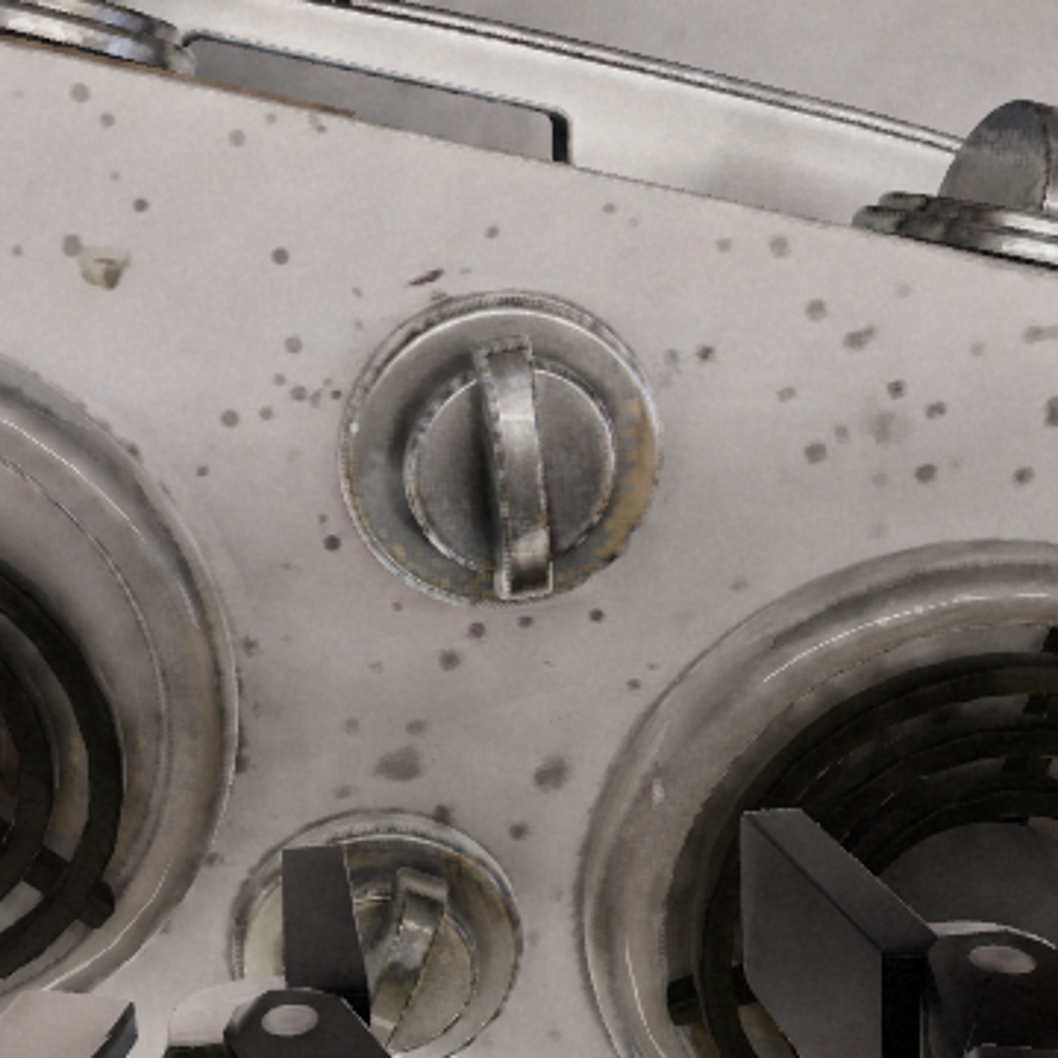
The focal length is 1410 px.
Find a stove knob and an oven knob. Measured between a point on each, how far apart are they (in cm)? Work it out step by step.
Stove knob: at (512, 459), depth ≈ 21.5 cm
Oven knob: at (1009, 168), depth ≈ 27.2 cm
Gap in the image plane ≈ 11.9 cm
Depth gap = 27.2 − 21.5 = 5.7 cm
Distance = √(gap in the image plane² + depth gap²) = √(11.9² + 5.7²) = 13.2 cm
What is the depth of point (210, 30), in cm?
33.5
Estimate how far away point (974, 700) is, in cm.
24.5
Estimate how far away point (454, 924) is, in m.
0.248
